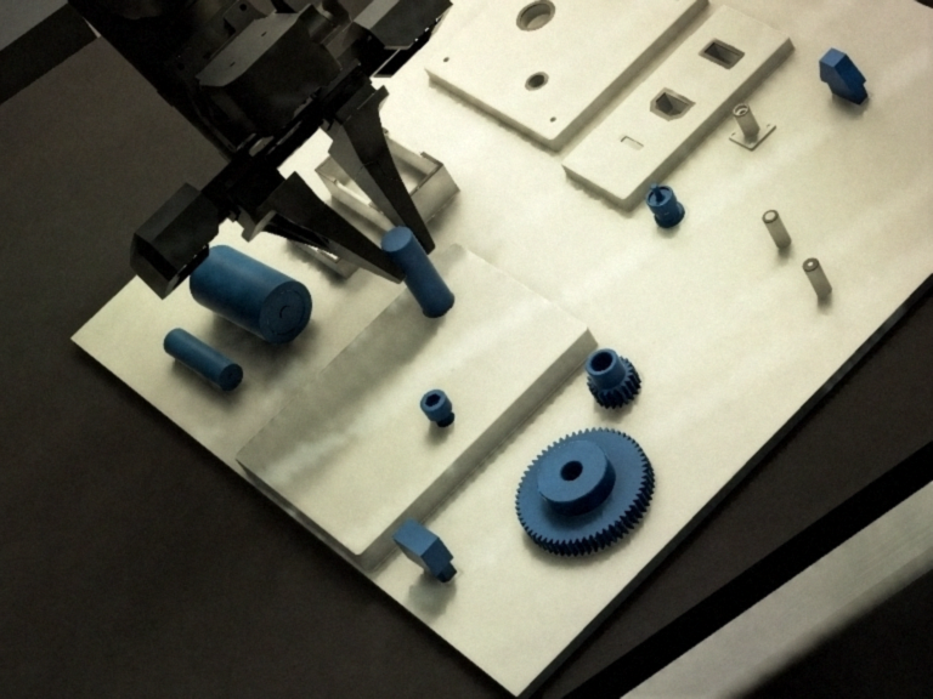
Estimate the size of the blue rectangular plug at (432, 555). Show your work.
Physical span ~ 3.2 cm
Edges: (400, 527), (454, 575)
Apparent span = sqrt((454 - 400)**2 + (575 - 527)**2) = 72 px
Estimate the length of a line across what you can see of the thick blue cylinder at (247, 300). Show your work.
Physical span ~ 3.3 cm
Edges: (235, 323), (267, 265)
Apparent span = sqrt((267 - 235)**2 + (323 - 265)**2) = 66 px
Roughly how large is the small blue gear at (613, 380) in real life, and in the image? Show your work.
Physical span ~ 2.8 cm
Edges: (595, 351), (628, 404)
Apparent span = sqrt((628 - 595)**2 + (404 - 351)**2) = 62 px
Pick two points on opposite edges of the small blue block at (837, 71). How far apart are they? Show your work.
Physical span ~ 2.9 cm
Edges: (823, 55), (863, 100)
Apparent span = sqrt((863 - 823)**2 + (100 - 55)**2) = 60 px
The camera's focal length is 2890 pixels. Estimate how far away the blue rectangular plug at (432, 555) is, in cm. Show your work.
Distance from the camera = focal length * physical span / apparent span = 2890 * 3.2 / 72 = 128.4 cm
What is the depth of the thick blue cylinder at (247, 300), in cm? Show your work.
Distance from the camera = focal length * physical span / apparent span = 2890 * 3.3 / 66 = 144.5 cm
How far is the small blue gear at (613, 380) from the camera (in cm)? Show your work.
Distance from the camera = focal length * physical span / apparent span = 2890 * 2.8 / 62 = 130.5 cm
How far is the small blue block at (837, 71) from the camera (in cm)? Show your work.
Distance from the camera = focal length * physical span / apparent span = 2890 * 2.9 / 60 = 139.7 cm
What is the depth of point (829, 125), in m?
1.356
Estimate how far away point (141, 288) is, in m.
1.492
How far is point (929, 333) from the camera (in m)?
1.261
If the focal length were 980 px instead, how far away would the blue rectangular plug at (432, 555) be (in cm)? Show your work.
Distance from the camera = focal length * physical span / apparent span = 980 * 3.2 / 72 = 43.6 cm
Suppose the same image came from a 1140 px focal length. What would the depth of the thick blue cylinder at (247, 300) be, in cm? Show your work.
Distance from the camera = focal length * physical span / apparent span = 1140 * 3.3 / 66 = 57.0 cm
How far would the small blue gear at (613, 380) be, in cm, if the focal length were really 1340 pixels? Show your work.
Distance from the camera = focal length * physical span / apparent span = 1340 * 2.8 / 62 = 60.5 cm
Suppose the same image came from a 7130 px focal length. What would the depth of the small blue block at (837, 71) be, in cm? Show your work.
Distance from the camera = focal length * physical span / apparent span = 7130 * 2.9 / 60 = 344.6 cm
